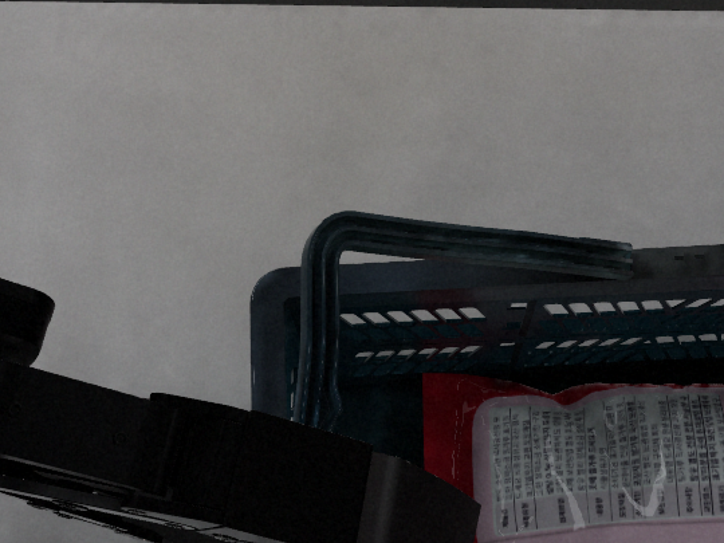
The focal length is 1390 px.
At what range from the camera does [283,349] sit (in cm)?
47.5

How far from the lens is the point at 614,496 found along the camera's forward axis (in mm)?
553

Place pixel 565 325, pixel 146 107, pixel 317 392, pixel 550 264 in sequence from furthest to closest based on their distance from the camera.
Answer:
pixel 146 107
pixel 565 325
pixel 550 264
pixel 317 392

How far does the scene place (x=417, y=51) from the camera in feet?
2.236

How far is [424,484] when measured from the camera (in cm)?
32.2

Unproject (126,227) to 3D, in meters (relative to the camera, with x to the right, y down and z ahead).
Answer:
(-0.112, -0.021, 0.662)

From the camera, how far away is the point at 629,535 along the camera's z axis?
0.545 meters

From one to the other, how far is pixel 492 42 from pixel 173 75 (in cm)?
15.7

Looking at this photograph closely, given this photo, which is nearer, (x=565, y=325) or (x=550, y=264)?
(x=550, y=264)

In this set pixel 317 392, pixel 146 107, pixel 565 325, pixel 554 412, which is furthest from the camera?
pixel 146 107

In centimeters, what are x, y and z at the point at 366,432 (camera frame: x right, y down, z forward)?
(0.2, 7.2, 62.1)

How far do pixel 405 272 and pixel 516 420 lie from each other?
127 mm

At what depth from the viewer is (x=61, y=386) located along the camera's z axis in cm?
29.9

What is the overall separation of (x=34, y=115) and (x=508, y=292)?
0.980 feet

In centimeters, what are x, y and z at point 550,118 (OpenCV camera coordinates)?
(9.0, -7.3, 66.7)

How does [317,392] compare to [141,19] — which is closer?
[317,392]

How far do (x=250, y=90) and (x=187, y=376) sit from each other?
145mm

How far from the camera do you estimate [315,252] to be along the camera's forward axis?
42.2cm

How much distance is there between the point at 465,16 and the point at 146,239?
0.625ft

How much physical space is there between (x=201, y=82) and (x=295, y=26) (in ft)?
0.178

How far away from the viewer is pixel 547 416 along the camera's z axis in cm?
57.7

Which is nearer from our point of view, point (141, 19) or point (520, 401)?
point (520, 401)

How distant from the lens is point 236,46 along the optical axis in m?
0.688
